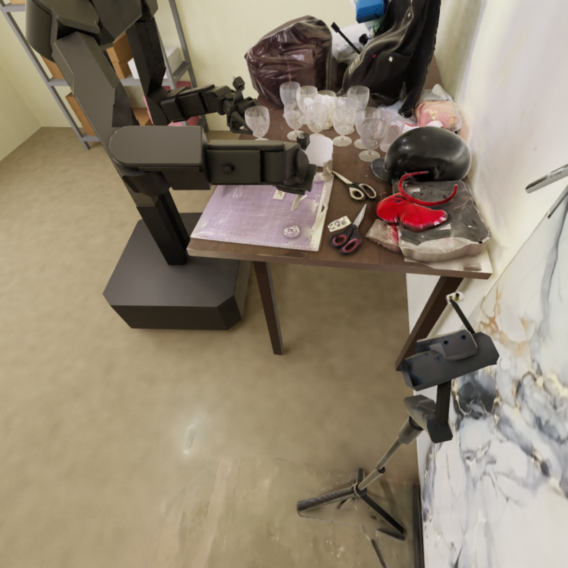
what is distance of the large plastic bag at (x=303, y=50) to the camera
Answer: 116.8 centimeters
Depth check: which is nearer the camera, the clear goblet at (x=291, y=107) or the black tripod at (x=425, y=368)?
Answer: the black tripod
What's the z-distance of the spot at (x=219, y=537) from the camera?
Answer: 108.7 centimeters
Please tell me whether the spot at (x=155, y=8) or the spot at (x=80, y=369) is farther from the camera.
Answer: the spot at (x=80, y=369)
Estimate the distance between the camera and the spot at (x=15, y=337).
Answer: 162.9 centimeters
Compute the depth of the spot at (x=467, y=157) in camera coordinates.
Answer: 87.2 centimeters
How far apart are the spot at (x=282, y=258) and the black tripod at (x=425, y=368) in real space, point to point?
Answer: 49.1 centimeters
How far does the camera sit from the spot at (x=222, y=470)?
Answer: 120.6 centimeters
